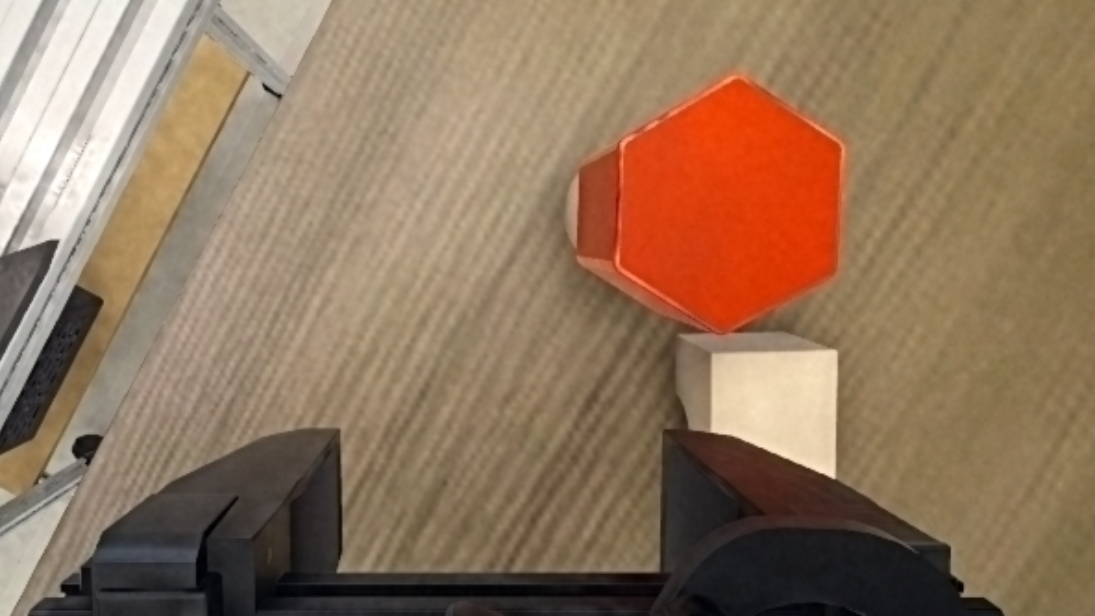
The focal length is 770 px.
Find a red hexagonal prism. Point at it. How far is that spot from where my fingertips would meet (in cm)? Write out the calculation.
Where the fingertips would meet: pixel (498, 494), depth ≈ 12.6 cm
Red hexagonal prism: pixel (666, 219), depth ≈ 13.0 cm
Ahead = object depth - fingertip depth = 13.0 - 12.6 = 0.4 cm
Right of the fingertips ≈ 2.9 cm
Down from the fingertips ≈ -4.6 cm
Distance = √(ahead² + right² + down²) = √(0.4² + 2.9² + (-4.6)²) = 5.5 cm
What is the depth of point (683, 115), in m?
0.129
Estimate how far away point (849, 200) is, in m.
0.203
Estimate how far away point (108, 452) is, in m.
0.206
